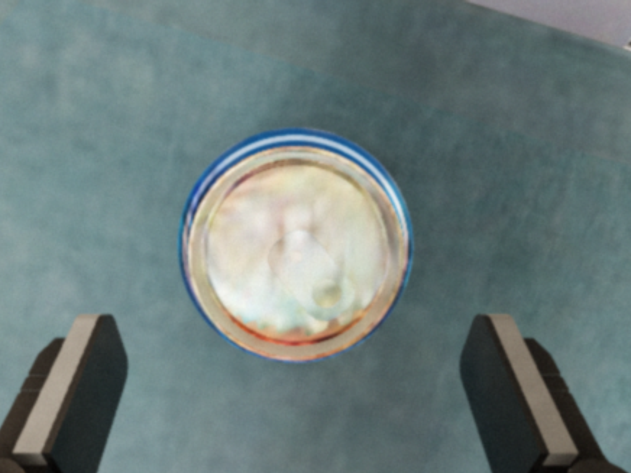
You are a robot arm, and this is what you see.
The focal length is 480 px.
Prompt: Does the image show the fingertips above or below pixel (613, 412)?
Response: Above.

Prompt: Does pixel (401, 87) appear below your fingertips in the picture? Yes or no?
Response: No.

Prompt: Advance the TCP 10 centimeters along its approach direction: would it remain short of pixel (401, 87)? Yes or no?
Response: Yes.

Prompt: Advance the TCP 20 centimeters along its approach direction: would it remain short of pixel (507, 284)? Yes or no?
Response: No.

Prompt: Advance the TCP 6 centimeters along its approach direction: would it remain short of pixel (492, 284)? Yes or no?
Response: Yes.

